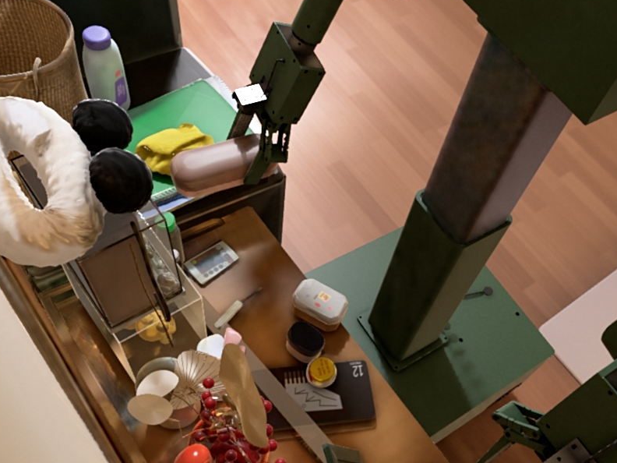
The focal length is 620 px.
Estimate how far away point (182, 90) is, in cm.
113.8
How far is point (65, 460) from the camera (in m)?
0.336
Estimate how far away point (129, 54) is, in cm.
120.7
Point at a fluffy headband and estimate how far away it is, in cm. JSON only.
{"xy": [27, 234], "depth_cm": 58.5}
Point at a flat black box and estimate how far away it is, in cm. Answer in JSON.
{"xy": [331, 408], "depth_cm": 98.2}
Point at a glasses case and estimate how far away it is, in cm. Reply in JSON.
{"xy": [219, 160], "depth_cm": 91.5}
